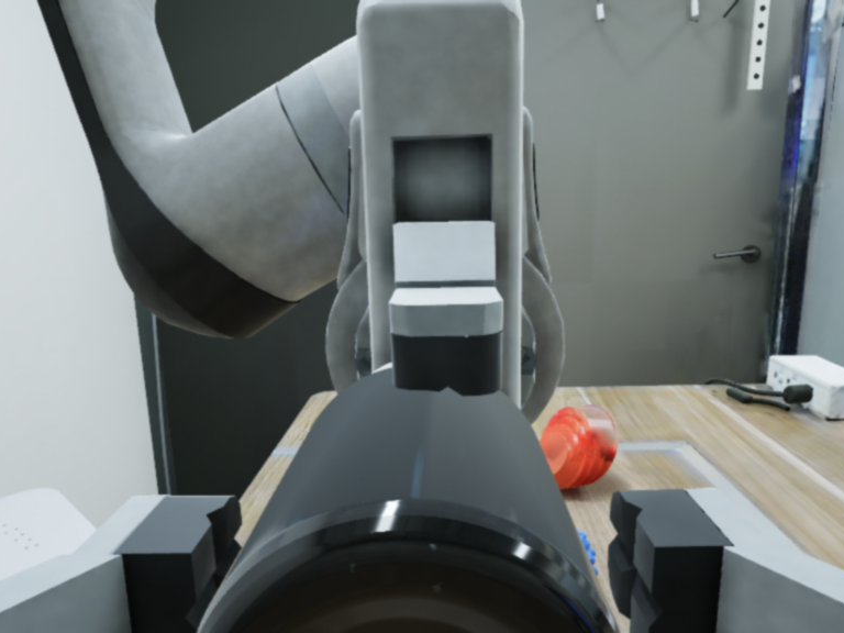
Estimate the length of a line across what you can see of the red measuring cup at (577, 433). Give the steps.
True size ~ 7.4 cm
Endpoints: (566, 406), (597, 480)
Size in pixels = sqrt((597 - 566)**2 + (480 - 406)**2) = 80 px
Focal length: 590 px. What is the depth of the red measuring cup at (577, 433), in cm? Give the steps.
Depth = focal length * true size / size in pixels = 590 * 7.4 / 80 = 54.6 cm
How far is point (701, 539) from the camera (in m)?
0.072
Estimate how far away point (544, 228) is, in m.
1.971
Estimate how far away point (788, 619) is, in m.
0.064
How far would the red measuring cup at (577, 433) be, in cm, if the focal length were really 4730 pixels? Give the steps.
Depth = focal length * true size / size in pixels = 4730 * 7.4 / 80 = 437.5 cm
